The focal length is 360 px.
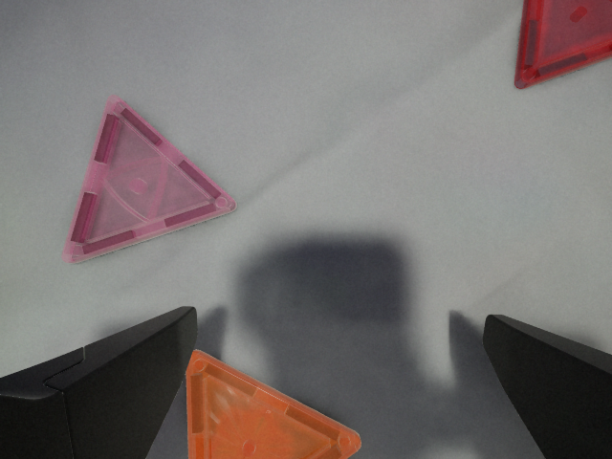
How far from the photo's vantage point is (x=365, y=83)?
153 mm

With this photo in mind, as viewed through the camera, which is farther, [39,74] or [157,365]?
[39,74]

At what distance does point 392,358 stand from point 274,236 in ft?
0.22

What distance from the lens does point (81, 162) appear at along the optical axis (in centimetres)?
15.3

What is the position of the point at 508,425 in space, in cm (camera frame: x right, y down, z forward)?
(7.5, 7.3, 13.4)

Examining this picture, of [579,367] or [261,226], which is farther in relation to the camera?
[261,226]

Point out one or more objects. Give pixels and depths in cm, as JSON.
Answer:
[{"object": "pink triangle tile", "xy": [134, 207], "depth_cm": 14.4}]

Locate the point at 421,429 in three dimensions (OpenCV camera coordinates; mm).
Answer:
(43, 75, 134)

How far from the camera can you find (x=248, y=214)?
0.15m

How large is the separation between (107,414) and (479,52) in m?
0.18

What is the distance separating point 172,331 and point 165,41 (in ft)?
0.43

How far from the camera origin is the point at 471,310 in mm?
140

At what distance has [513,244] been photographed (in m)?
0.14

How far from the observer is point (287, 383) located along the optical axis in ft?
0.45

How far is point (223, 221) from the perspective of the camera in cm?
14.8

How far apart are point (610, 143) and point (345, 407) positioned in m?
0.15

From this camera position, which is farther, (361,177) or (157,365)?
(361,177)

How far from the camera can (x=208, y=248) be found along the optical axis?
146mm
